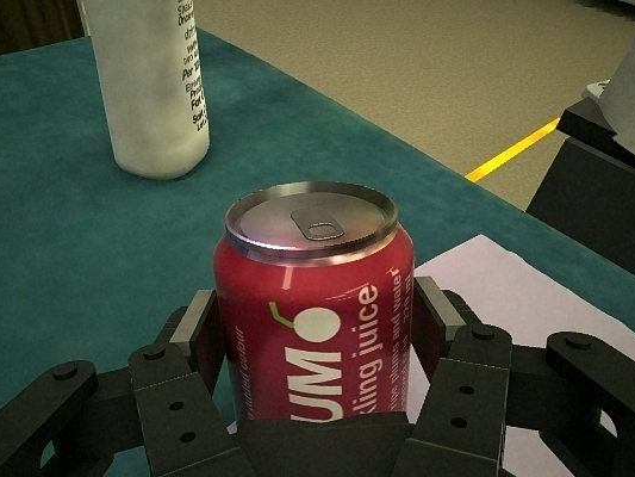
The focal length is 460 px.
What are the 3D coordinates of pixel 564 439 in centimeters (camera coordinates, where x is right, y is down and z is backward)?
(5.3, 4.3, -10.2)

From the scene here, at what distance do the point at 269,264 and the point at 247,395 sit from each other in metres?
0.045

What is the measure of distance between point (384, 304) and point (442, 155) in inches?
63.97

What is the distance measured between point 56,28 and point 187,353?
1.121 meters

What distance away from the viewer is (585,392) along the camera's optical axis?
0.303 feet

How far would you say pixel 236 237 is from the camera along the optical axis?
12.3cm

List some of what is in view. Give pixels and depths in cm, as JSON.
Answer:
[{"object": "white bottle", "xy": [144, 118], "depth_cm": 28.1}, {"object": "red drink can", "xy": [350, 328], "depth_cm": 12.0}]

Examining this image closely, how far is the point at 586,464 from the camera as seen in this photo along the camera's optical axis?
9.5 centimetres

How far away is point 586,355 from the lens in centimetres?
9.8

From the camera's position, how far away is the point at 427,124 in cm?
180.4

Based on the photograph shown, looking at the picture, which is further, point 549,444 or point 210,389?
point 210,389

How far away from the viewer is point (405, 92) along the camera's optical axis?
6.494 feet

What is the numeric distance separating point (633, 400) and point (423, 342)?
0.184 feet

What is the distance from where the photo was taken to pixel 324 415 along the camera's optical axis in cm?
13.0

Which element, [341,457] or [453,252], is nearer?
[341,457]

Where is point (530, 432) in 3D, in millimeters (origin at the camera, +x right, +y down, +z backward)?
(96, 87, -214)

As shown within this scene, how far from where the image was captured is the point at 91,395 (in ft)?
0.327

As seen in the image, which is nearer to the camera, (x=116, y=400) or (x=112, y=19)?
(x=116, y=400)
